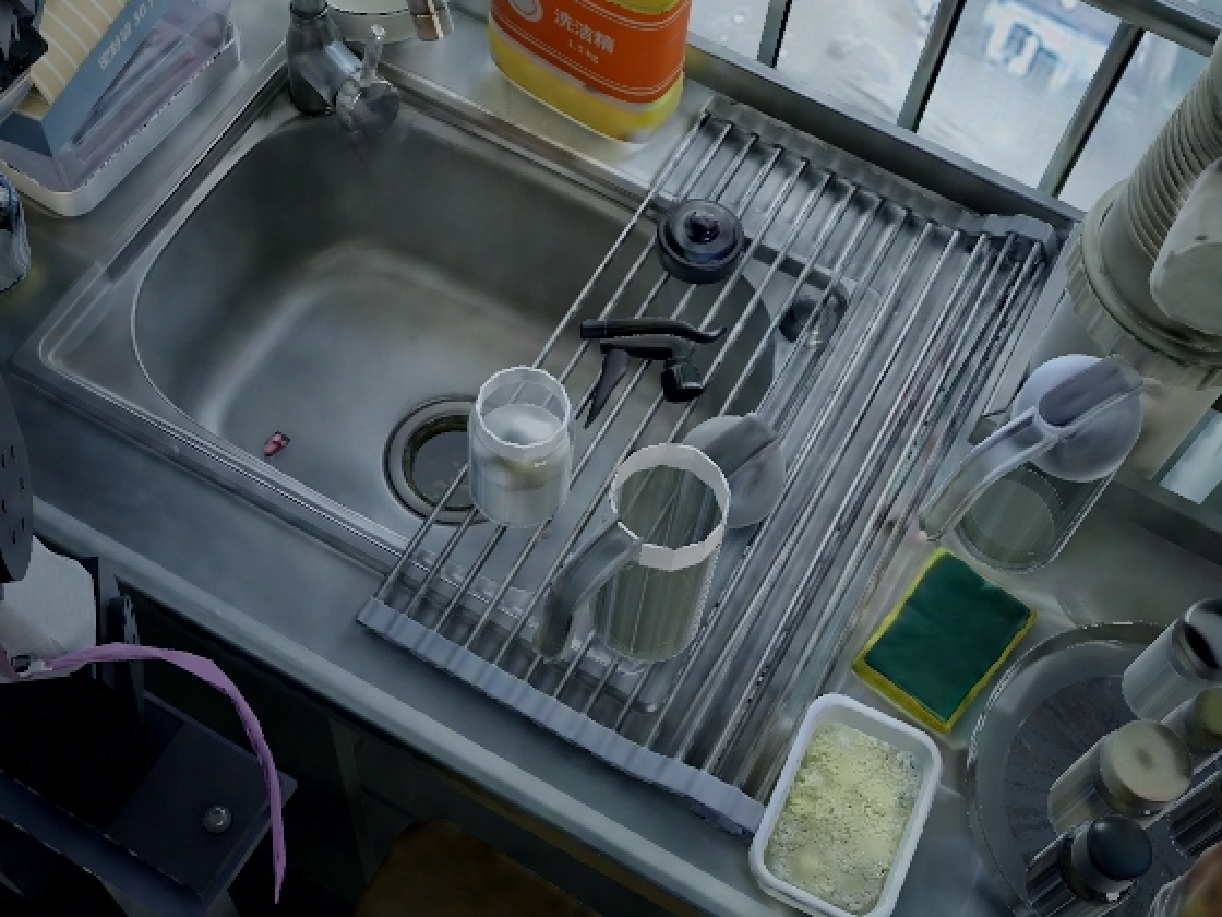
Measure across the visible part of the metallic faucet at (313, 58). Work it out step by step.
Physical span ≈ 5.0 cm
Opposite edges: (286, 61), (355, 55)
Span in pixels = sqrt((355 - 286)^2 + (61 - 55)^2) = 69 px
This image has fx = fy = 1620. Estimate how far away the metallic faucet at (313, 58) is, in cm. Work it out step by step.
Depth = focal length * physical span / span in pixels = 1620 * 5.0 / 69 = 117.4 cm
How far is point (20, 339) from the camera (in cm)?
106.3
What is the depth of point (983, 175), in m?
1.145
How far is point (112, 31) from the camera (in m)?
1.067
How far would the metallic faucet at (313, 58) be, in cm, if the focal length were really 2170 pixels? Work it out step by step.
Depth = focal length * physical span / span in pixels = 2170 * 5.0 / 69 = 157.2 cm
